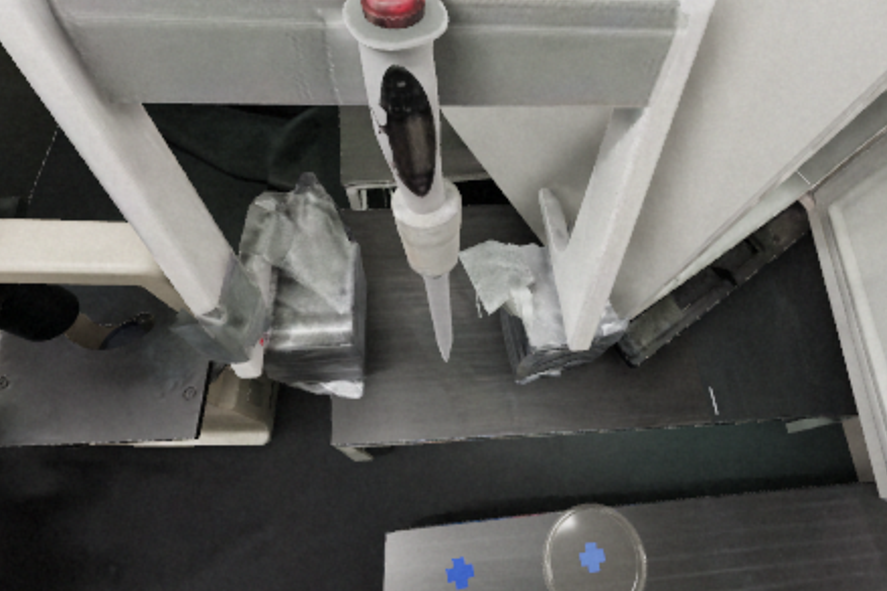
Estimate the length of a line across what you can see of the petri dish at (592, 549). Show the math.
Actual size ~ 9.3 cm
Opposite edges: (543, 565), (648, 565)
Size in the image = 648 - 543 = 105 px
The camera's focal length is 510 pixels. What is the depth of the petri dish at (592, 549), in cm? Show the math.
Depth = focal length * actual size / size in the image = 510 * 9.3 / 105 = 45.2 cm
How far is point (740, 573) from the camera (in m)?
0.470
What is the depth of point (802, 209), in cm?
64.8
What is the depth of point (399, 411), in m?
0.501
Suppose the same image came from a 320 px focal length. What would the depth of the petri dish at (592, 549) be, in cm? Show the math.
Depth = focal length * actual size / size in the image = 320 * 9.3 / 105 = 28.3 cm
